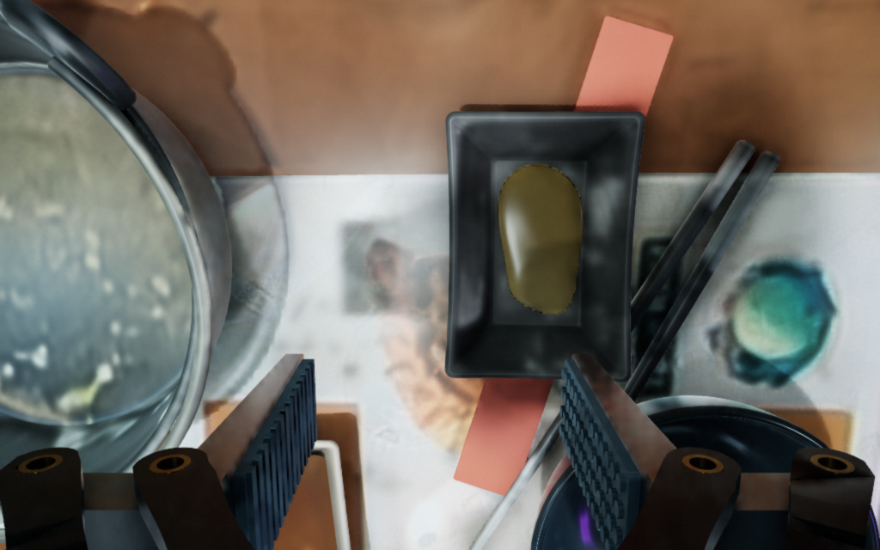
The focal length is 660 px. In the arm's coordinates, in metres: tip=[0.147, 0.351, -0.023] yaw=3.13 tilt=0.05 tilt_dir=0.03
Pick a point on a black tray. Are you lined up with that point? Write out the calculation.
Black tray: pixel (514, 210)
Where the gripper would land: (447, 320)
Error right in the picture ≈ 0.024 m
Error up in the picture ≈ 0.038 m
Picture right, in the arm's axes = (cos(yaw), sin(yaw)) = (cos(3.13), sin(3.13)) = (-1.000, 0.012)
Picture up, in the arm's axes = (-sin(yaw), cos(yaw)) = (-0.012, -1.000)
Move = error right × picture right + error up × picture up = 0.024 × (-1.000, 0.012) + 0.038 × (-0.012, -1.000) = (-0.024, -0.038) m
New position = tip + move = (0.147, 0.351) + (-0.024, -0.038) = (0.123, 0.313) m
Length of the move = √((-0.024)² + (-0.038)²) = 0.045 m
Lined up (within 0.02 m)? 0.045 ≥ 0.02, so no
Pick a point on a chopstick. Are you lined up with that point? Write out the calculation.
Chopstick: pixel (664, 267)
Where the gripper would land: (447, 320)
Error right in the picture ≈ 0.082 m
Error up in the picture ≈ 0.017 m
Picture right, in the arm's axes = (cos(yaw), sin(yaw)) = (cos(3.13), sin(3.13)) = (-1.000, 0.012)
Picture up, in the arm's axes = (-sin(yaw), cos(yaw)) = (-0.012, -1.000)
Move = error right × picture right + error up × picture up = 0.082 × (-1.000, 0.012) + 0.017 × (-0.012, -1.000) = (-0.082, -0.016) m
New position = tip + move = (0.147, 0.351) + (-0.082, -0.016) = (0.065, 0.335) m
Length of the move = √((-0.082)² + (-0.016)²) = 0.084 m
Lined up (within 0.02 m)? 0.084 ≥ 0.02, so no
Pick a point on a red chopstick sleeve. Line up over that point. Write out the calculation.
Red chopstick sleeve: pixel (515, 406)
Where the gripper would land: (447, 320)
Error right in the picture ≈ 0.027 m
Error up in the picture ≈ -0.043 m
Picture right, in the arm's axes = (cos(yaw), sin(yaw)) = (cos(3.13), sin(3.13)) = (-1.000, 0.012)
Picture up, in the arm's axes = (-sin(yaw), cos(yaw)) = (-0.012, -1.000)
Move = error right × picture right + error up × picture up = 0.027 × (-1.000, 0.012) + (-0.043) × (-0.012, -1.000) = (-0.026, 0.043) m
New position = tip + move = (0.147, 0.351) + (-0.026, 0.043) = (0.121, 0.394) m
Length of the move = √((-0.026)² + 0.043²) = 0.050 m
Lined up to begin with (within 0.02 m)? 0.050 ≥ 0.02, so no
